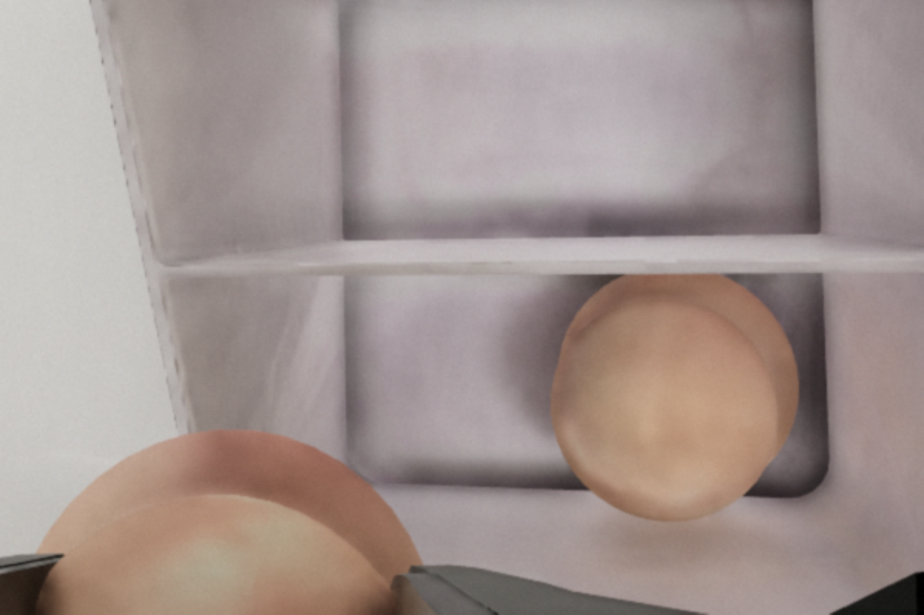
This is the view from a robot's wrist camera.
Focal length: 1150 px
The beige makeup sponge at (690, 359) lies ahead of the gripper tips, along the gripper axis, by 6 centimetres.
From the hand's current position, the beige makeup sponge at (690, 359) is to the right.
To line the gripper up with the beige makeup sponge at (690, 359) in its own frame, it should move 6 centimetres right and 3 centimetres down.
